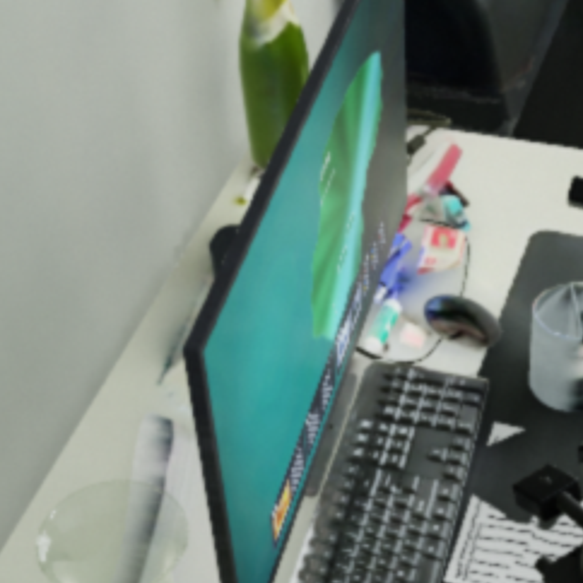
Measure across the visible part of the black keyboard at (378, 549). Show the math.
True size: about 13.4 cm
Edge pixels: (306, 532), (444, 566)
Size in pixels = sqrt((444 - 306)^2 + (566 - 532)^2) = 142 px
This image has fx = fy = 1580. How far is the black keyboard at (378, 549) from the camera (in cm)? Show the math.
Depth = focal length * true size / size in pixels = 1580 * 13.4 / 142 = 149.1 cm
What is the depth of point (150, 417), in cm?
159.0
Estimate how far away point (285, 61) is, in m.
1.80
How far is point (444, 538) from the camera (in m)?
1.48
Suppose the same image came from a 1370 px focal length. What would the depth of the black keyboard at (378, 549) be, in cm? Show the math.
Depth = focal length * true size / size in pixels = 1370 * 13.4 / 142 = 129.3 cm
